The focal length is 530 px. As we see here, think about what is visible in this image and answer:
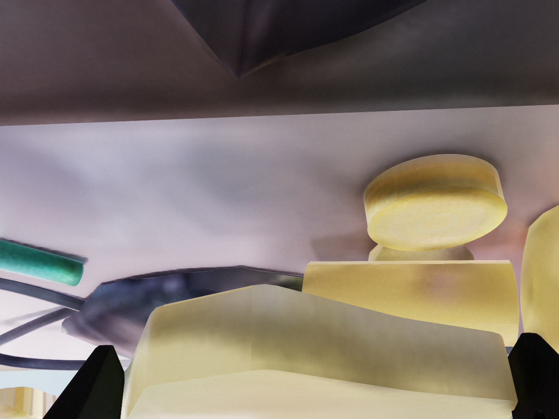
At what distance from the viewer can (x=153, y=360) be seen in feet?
0.30

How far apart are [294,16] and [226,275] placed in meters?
0.19

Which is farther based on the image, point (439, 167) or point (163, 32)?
point (439, 167)

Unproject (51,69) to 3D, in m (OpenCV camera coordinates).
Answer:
(-0.051, -0.032, 0.121)

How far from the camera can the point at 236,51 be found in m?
0.12

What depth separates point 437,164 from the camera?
0.660 ft

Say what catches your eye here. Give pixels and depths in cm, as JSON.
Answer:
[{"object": "small yellow disc", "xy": [435, 214], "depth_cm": 21.4}, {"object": "green rod", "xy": [59, 273], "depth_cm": 26.5}]

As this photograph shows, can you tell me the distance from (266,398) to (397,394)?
0.081ft

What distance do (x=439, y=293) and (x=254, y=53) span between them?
0.497ft

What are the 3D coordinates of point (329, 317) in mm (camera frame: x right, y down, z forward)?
(9, 19, 93)

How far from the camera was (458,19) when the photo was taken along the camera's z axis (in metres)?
0.11

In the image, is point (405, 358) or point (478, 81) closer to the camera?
point (405, 358)

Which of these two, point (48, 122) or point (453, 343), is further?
point (48, 122)

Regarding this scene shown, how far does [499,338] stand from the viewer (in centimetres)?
11.4

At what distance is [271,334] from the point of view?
0.08 m

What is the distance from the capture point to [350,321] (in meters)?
0.10

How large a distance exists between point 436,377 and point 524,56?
0.242ft

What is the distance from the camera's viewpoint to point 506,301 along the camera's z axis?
0.23 m
